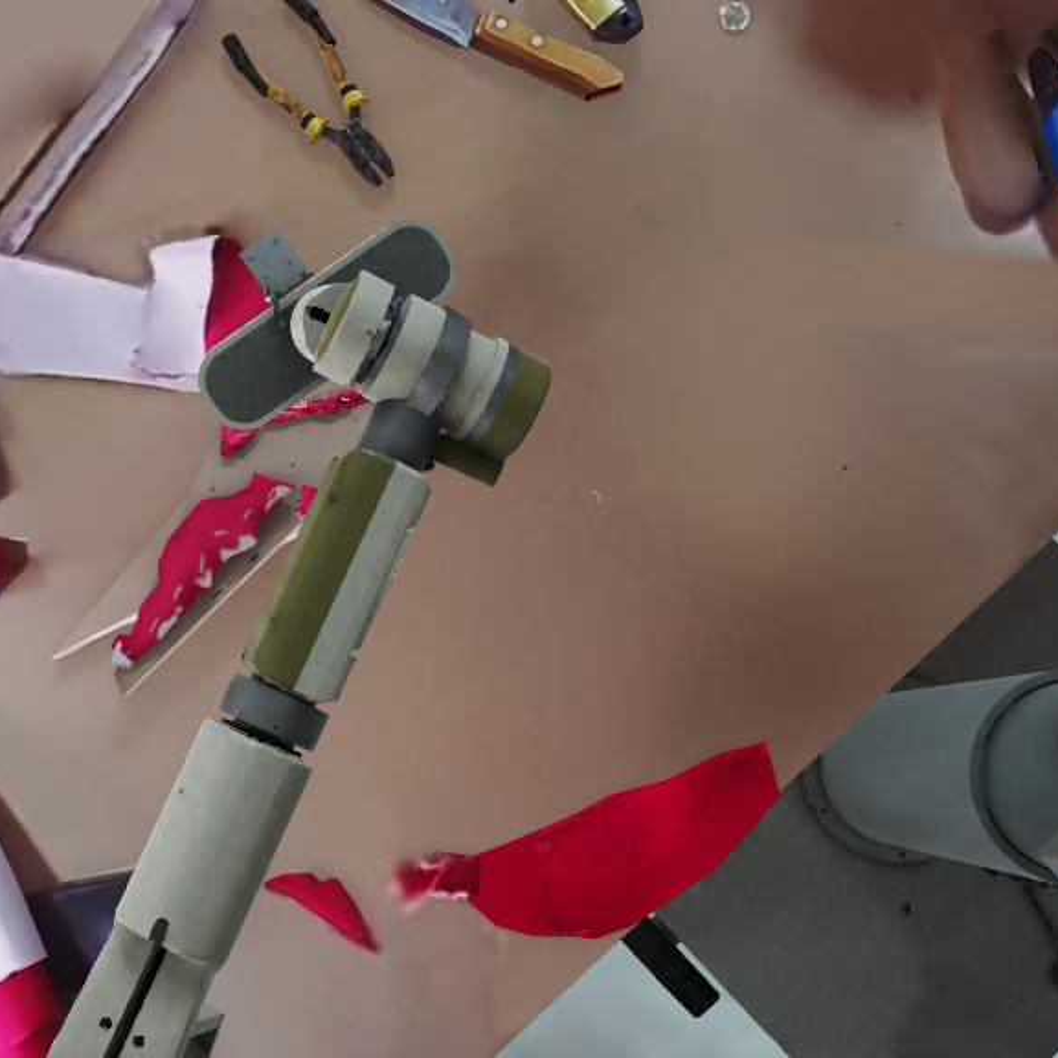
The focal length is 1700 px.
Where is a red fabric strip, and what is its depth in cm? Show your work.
Position in the image: (546, 888)
Edge pixels: (488, 919), (778, 789)
Apparent span = √((778 − 488)² + (919 − 789)²) = 318 px
Physical span ≈ 22.2 cm
Distance from the camera = focal length × physical span ÷ apparent span = 1700 × 22.2 ÷ 318 = 118.7 cm
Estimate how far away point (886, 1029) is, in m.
1.753
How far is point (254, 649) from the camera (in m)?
0.747
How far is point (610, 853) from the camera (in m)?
1.195
